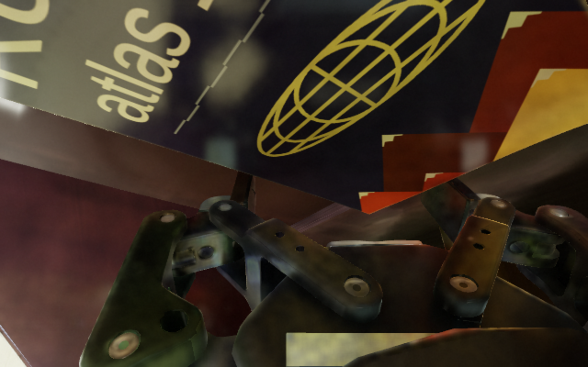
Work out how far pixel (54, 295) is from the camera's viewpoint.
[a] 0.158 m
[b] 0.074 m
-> a
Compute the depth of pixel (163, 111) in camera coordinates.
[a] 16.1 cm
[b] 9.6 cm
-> b
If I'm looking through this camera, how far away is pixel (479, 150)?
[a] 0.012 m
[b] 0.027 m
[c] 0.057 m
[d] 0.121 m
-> d
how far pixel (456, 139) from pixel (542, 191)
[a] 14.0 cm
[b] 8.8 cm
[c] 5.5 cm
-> a
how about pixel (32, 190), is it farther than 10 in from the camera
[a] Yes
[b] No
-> b
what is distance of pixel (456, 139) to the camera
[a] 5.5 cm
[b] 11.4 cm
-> b
